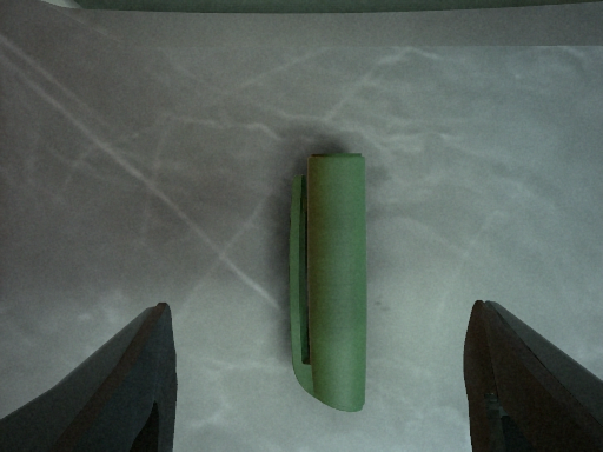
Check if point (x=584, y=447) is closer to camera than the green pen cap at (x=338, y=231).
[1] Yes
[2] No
1
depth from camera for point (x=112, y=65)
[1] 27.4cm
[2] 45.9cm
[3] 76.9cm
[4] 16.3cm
4
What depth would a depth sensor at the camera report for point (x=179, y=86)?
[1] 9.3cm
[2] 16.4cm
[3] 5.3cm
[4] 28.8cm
2
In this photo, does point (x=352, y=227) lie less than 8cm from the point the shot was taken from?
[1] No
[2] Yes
1
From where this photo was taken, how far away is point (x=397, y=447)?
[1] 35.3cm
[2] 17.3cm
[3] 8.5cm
2
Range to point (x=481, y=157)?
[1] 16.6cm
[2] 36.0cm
1
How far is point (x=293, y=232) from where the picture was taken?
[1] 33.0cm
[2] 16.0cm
2
